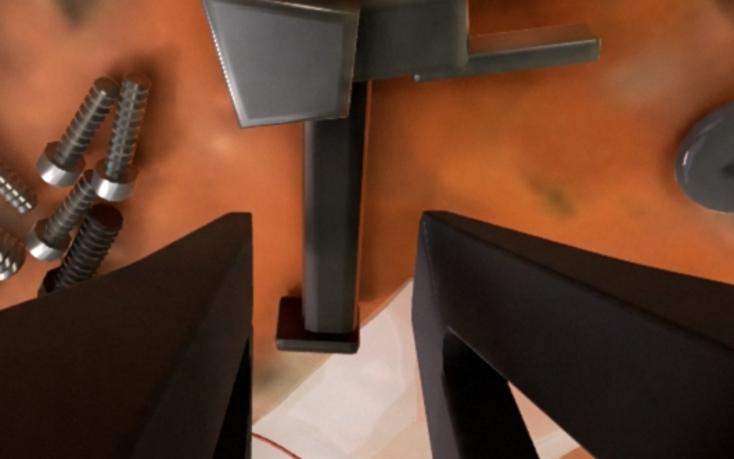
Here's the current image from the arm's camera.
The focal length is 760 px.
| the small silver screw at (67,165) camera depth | 83mm. |
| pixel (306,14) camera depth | 61mm. |
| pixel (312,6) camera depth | 61mm. |
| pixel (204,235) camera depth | 63mm. |
